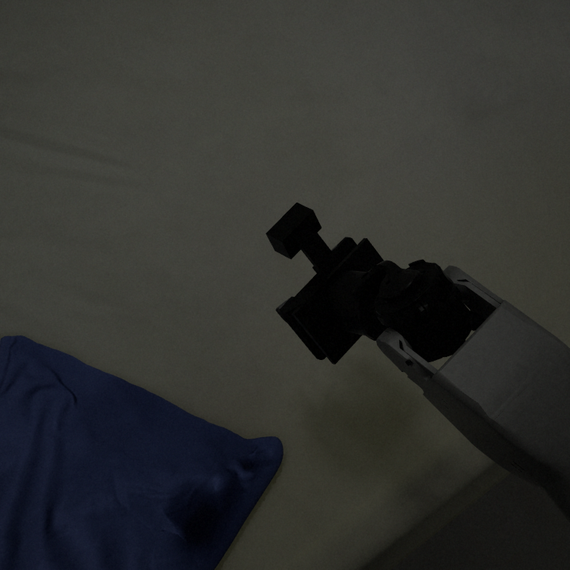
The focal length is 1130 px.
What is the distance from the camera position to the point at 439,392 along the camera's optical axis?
0.906m

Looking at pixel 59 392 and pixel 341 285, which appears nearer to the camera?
pixel 341 285

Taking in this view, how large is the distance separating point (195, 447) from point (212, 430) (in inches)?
0.99

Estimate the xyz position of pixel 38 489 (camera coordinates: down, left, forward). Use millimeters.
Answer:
(215, 259, 1185)

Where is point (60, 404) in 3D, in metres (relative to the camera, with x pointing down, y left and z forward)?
(0.130, 0.243, 1.224)

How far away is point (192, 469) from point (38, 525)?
0.551ft

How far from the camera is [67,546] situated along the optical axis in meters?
1.163

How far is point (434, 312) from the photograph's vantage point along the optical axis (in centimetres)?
91.0

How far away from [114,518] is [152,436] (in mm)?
94

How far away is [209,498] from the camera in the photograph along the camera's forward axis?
1.178m

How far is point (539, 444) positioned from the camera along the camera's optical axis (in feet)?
2.829

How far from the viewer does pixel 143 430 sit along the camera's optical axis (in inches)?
47.55

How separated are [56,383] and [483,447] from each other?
1.695 feet

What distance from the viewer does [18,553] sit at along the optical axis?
1161 mm

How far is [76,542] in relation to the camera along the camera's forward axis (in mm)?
1164

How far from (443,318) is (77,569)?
0.491 metres

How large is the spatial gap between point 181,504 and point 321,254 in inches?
13.20

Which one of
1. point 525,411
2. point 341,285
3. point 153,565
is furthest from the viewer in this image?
point 153,565

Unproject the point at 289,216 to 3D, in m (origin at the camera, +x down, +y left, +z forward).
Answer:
(-0.062, -0.004, 1.013)

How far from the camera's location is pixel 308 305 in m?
1.027

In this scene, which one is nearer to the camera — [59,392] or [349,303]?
[349,303]

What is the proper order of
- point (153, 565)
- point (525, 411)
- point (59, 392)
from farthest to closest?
point (59, 392) > point (153, 565) > point (525, 411)
